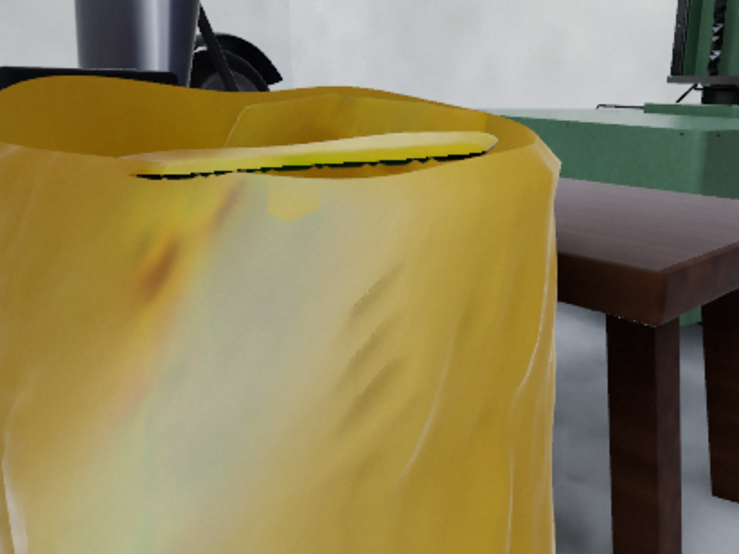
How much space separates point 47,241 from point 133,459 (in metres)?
0.113

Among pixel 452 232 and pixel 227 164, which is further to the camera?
pixel 227 164

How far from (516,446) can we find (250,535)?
0.353 ft

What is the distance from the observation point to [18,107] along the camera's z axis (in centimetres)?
39.9

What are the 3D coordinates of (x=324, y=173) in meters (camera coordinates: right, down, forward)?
(-0.020, -0.053, 0.369)

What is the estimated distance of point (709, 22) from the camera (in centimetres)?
99.6

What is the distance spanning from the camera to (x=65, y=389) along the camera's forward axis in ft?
0.782

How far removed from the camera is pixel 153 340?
0.717 feet

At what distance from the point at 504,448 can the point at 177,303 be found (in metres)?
0.122

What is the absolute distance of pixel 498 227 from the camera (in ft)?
0.669

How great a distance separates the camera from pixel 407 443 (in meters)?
0.206

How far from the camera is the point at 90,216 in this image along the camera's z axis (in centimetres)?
25.9

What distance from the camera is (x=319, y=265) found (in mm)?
200

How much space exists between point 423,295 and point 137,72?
4.459ft

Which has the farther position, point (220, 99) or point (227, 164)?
point (220, 99)

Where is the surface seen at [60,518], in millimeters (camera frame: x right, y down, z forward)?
(-84, 68, 208)

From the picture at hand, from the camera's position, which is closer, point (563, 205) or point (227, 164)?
point (227, 164)
